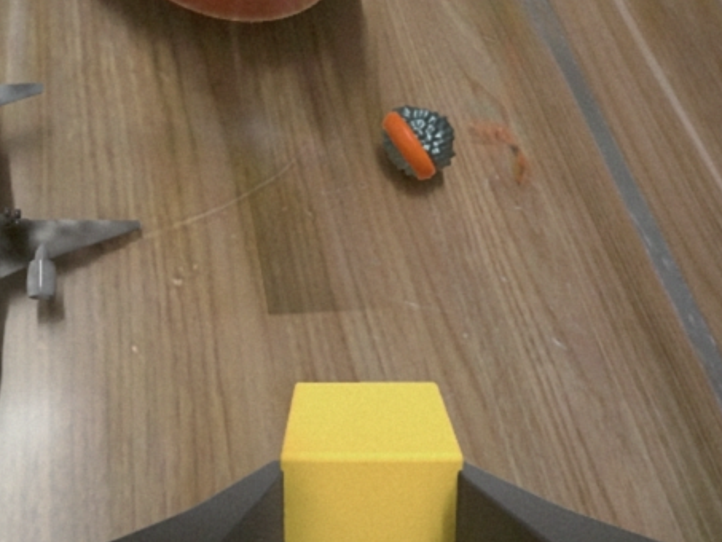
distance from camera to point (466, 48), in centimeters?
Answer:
Roughly 40.2 centimeters.
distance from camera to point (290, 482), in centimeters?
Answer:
Roughly 8.7 centimeters.
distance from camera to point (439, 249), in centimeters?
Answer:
Roughly 31.0 centimeters.
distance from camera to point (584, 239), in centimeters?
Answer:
Roughly 35.6 centimeters.
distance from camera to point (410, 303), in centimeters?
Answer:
Roughly 28.8 centimeters.
